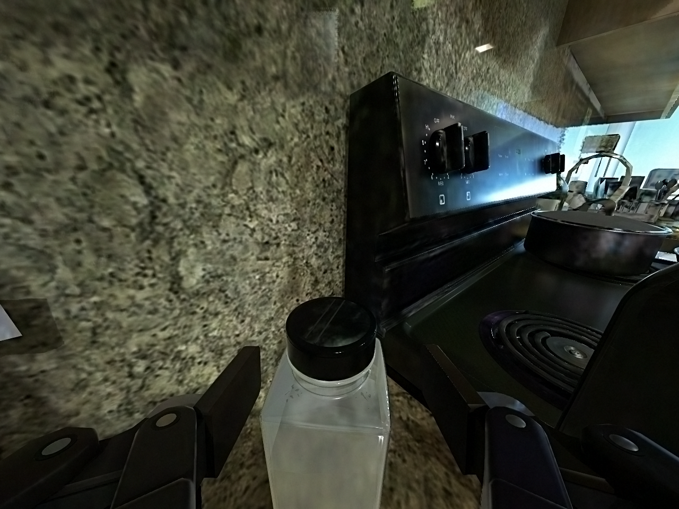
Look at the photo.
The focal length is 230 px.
The surface at (x=0, y=46) sits 24 cm from the gripper's fingertips.
The surface at (x=231, y=200) sits 18 cm from the gripper's fingertips.
